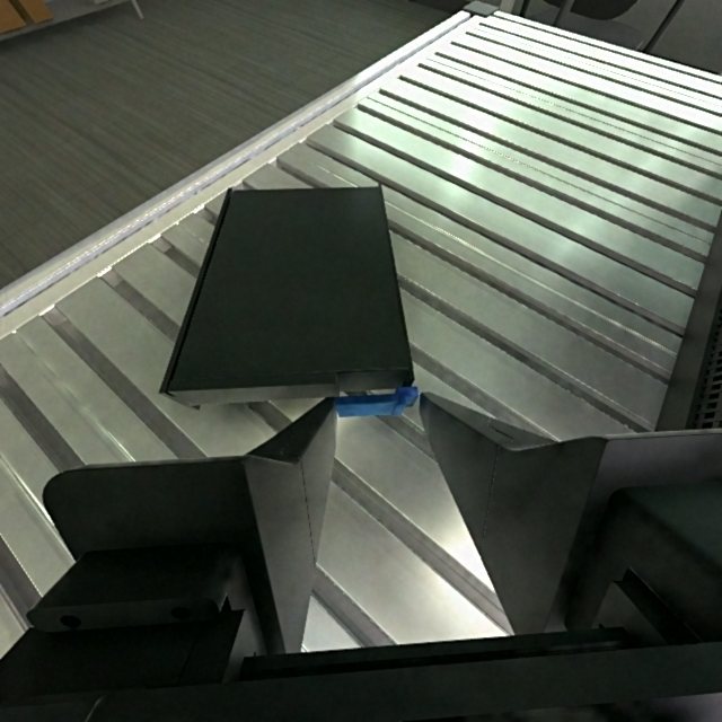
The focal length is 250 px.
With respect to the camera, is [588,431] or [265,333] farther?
[588,431]

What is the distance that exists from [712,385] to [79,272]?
0.384m

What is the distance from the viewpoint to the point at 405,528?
128 mm

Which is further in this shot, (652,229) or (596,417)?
(652,229)

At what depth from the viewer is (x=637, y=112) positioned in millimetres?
265

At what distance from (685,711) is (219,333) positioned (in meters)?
0.138

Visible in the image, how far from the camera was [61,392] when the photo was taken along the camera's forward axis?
139 millimetres

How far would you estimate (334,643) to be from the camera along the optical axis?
10.2 cm

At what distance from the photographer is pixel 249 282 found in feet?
0.421

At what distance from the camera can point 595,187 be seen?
0.709 ft

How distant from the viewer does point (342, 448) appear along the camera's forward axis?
0.429ft

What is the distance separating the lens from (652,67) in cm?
30.6

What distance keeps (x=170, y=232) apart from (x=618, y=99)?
1.580 ft

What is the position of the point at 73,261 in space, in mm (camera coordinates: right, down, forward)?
(-202, -70, 175)

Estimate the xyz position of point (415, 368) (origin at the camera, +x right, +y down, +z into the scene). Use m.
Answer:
(0.033, 0.004, 0.149)

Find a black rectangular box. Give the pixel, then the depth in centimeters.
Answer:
[316, 270], 13.3 centimeters

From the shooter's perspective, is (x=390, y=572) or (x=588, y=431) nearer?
(x=390, y=572)

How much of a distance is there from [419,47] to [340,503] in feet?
1.696
